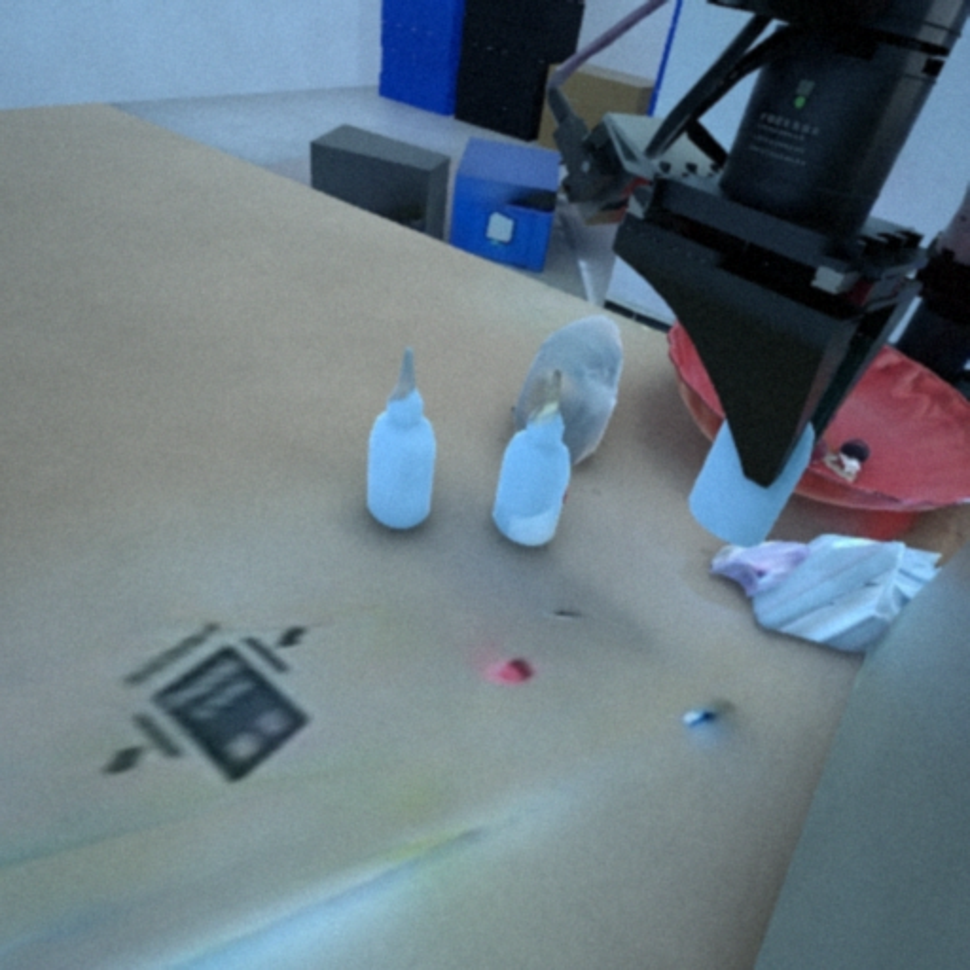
Can the hand, opened 7 cm, get around the bottle seen at (531, 504)? Yes or no?

yes

Checking: how far is the crumpled pale lavender scrap seen at (764, 567) from the bottle seen at (531, 504), in cm?

14.2 cm

